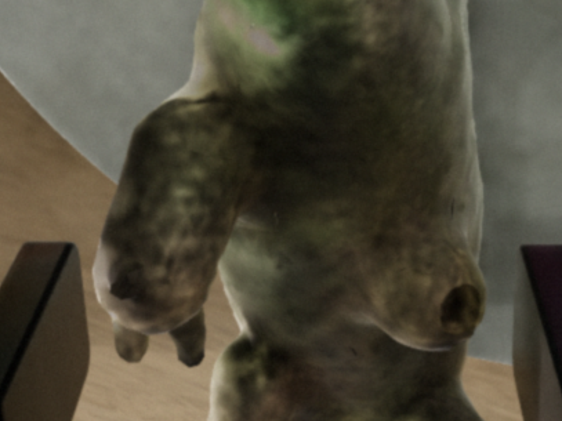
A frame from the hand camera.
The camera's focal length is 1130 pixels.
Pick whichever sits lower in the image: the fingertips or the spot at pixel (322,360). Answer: the spot at pixel (322,360)
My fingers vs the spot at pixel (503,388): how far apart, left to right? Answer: right by 0.038 meters
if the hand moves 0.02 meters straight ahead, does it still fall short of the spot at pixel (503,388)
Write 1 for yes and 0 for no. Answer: 1
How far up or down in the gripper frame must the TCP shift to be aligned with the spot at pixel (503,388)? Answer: down by 0.061 meters
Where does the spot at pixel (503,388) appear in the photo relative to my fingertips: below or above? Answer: below
